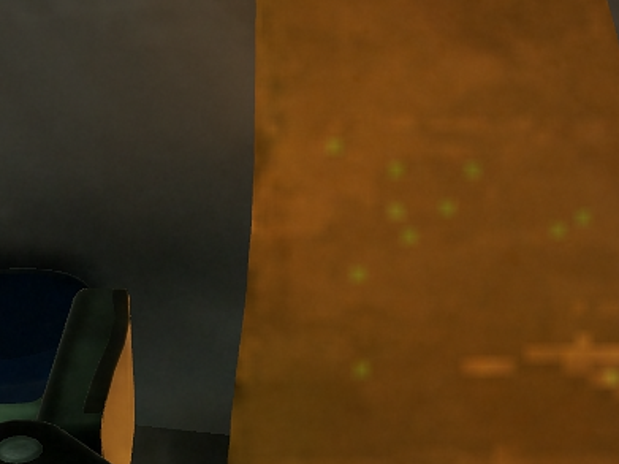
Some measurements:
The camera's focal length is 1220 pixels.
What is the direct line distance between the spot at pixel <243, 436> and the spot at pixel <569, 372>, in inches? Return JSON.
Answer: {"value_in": 1.7}
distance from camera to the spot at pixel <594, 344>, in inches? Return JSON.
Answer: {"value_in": 6.4}
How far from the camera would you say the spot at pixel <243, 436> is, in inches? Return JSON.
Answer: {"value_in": 6.1}
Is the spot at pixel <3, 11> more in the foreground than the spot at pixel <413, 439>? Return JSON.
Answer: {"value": false}
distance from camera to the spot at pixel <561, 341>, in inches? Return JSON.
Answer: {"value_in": 6.4}
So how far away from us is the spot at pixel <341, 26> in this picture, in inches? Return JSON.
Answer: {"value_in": 7.1}
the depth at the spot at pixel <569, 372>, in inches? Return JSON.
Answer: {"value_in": 6.4}
